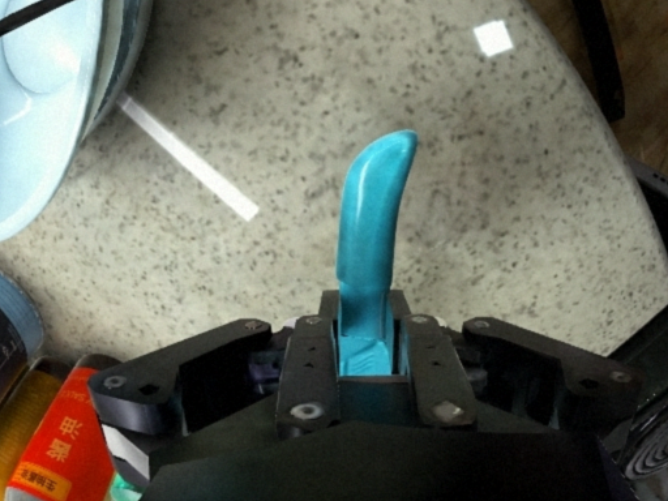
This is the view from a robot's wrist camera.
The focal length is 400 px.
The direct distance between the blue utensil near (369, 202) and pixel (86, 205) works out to 183 millimeters.
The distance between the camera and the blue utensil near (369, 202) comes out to 131 millimeters.
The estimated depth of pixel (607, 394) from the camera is 67 millimeters.
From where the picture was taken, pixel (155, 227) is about 218 millimeters away.
